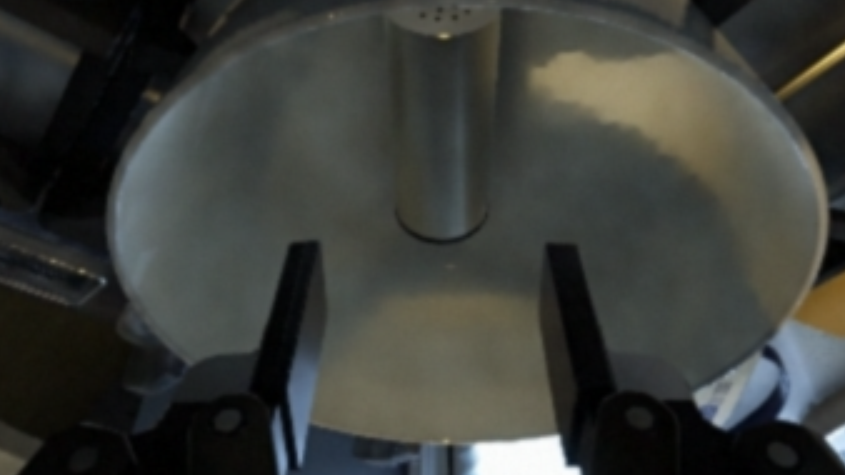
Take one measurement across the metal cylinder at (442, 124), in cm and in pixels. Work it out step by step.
True size ~ 2.9 cm
Endpoints: (390, 121), (492, 127)
Size in pixels = sqrt((492 - 390)**2 + (127 - 121)**2) = 102 px
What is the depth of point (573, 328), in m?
0.12
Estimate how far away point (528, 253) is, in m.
0.27
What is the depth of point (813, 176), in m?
0.15
